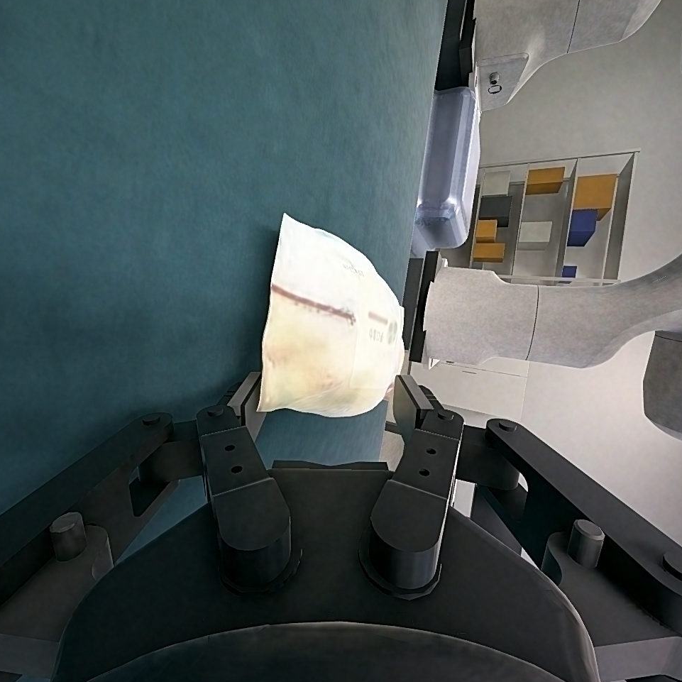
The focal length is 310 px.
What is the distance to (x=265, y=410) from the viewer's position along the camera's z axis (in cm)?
12.9

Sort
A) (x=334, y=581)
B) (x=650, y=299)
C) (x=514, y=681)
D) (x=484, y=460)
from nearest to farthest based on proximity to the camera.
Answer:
(x=514, y=681) → (x=334, y=581) → (x=484, y=460) → (x=650, y=299)

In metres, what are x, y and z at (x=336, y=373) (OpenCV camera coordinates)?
(-0.003, 0.015, 0.149)

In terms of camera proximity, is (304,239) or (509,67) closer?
(304,239)

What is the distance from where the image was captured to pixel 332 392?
0.515 feet

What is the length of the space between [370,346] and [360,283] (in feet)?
0.122

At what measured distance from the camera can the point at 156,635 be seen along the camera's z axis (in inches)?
1.79

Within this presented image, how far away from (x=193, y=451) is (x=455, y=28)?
692mm

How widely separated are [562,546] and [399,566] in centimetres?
4.4

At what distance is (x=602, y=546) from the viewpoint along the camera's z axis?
0.066 metres

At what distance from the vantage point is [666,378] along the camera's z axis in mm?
388

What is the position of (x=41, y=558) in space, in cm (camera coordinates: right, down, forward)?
(-5.8, 4.2, 6.0)

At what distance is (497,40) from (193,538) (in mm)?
729

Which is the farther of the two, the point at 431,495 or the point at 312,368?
the point at 312,368

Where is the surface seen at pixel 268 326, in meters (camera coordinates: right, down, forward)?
(-0.030, -0.006, 0.127)

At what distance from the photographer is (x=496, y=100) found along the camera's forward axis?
1.980 ft

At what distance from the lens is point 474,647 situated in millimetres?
26

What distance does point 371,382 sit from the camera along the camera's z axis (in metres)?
0.194

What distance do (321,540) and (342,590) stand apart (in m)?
0.010

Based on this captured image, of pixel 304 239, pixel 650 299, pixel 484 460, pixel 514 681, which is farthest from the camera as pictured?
pixel 650 299

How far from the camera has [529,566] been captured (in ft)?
0.194

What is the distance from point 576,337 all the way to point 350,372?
0.373 m

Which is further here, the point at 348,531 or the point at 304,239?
the point at 304,239
